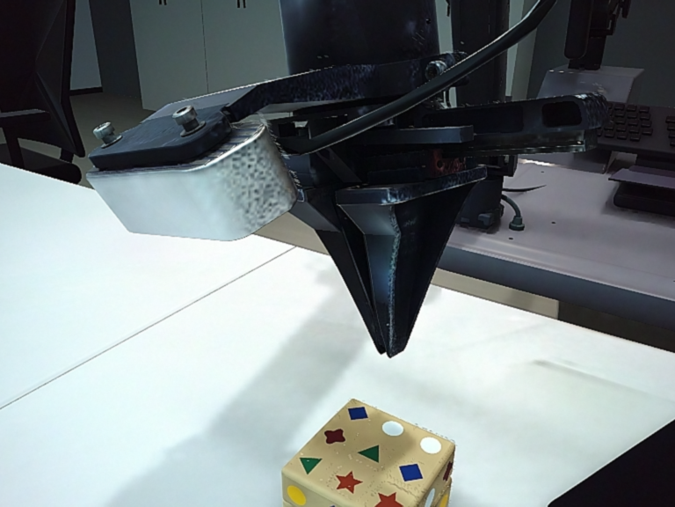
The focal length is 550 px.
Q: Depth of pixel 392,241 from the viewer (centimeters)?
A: Roughly 19.9 centimetres.
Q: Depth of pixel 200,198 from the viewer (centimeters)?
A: Roughly 13.4 centimetres.
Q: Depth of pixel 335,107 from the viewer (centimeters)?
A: Roughly 18.9 centimetres.
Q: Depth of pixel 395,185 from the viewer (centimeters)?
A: Roughly 19.1 centimetres.
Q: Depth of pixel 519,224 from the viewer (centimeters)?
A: Roughly 65.4 centimetres.
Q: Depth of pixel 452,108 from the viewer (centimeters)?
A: Roughly 18.1 centimetres.
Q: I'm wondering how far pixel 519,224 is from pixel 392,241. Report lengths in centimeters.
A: Roughly 49.7 centimetres.
